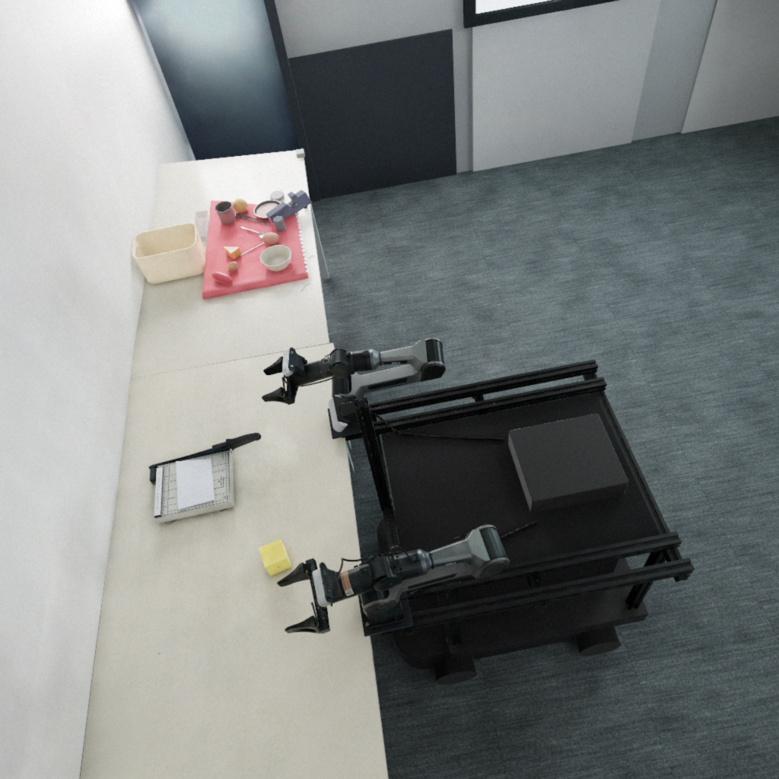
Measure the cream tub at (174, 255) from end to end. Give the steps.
Physical size ≈ 25.1 cm
Opposite edges: (136, 260), (203, 246)
Size in pixels = √((203 - 136)² + (260 - 246)²) = 68 px
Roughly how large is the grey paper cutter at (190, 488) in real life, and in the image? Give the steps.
Physical size ≈ 22.6 cm
Opposite edges: (155, 496), (233, 479)
Size in pixels = √((233 - 155)² + (496 - 479)²) = 80 px
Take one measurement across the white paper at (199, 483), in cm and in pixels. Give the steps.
Physical size ≈ 10.6 cm
Opposite edges: (177, 485), (212, 482)
Size in pixels = √((212 - 177)² + (485 - 482)²) = 35 px
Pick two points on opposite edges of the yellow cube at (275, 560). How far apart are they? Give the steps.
Physical size ≈ 8.1 cm
Opposite edges: (268, 543), (280, 571)
Size in pixels = √((280 - 268)² + (571 - 543)²) = 30 px
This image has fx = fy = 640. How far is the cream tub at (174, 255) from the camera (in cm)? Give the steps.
Depth = focal length × physical size / size in pixels = 640 × 25.1 / 68 = 236.2 cm
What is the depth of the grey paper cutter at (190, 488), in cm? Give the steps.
Depth = focal length × physical size / size in pixels = 640 × 22.6 / 80 = 180.8 cm
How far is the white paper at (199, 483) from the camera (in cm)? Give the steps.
Depth = focal length × physical size / size in pixels = 640 × 10.6 / 35 = 193.8 cm
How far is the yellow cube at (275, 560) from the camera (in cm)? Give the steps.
Depth = focal length × physical size / size in pixels = 640 × 8.1 / 30 = 172.8 cm
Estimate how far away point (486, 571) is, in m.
1.44
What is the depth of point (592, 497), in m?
1.73
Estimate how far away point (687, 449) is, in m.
2.64
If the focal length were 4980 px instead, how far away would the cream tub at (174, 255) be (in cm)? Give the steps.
Depth = focal length × physical size / size in pixels = 4980 × 25.1 / 68 = 1838.2 cm
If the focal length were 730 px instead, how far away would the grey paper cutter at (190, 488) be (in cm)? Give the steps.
Depth = focal length × physical size / size in pixels = 730 × 22.6 / 80 = 206.2 cm
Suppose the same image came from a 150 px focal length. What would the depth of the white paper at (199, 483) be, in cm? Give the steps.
Depth = focal length × physical size / size in pixels = 150 × 10.6 / 35 = 45.4 cm
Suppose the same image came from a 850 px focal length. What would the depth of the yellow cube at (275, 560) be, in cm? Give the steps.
Depth = focal length × physical size / size in pixels = 850 × 8.1 / 30 = 229.5 cm
